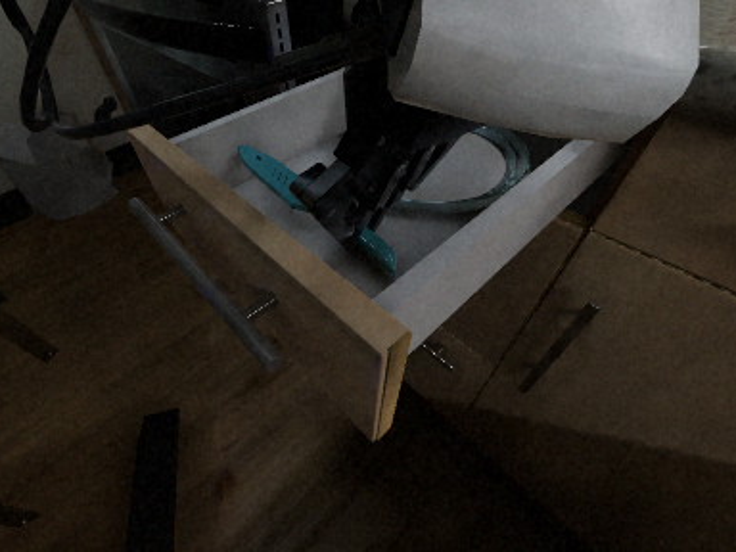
Estimate how far from the lens the teal knife located at (384, 255) is.
Options: 407mm | 271mm
Answer: 271mm
Estimate how far from the lens the spot at (156, 290) is.
Options: 702mm | 421mm | 1946mm | 1169mm
Answer: 1169mm
Estimate how far from the lens the spot at (721, 87) is.
Options: 467mm | 241mm | 124mm
Answer: 241mm
Estimate how far from the lens the spot at (265, 424) is.
Options: 896mm | 1286mm | 625mm | 436mm
Answer: 896mm
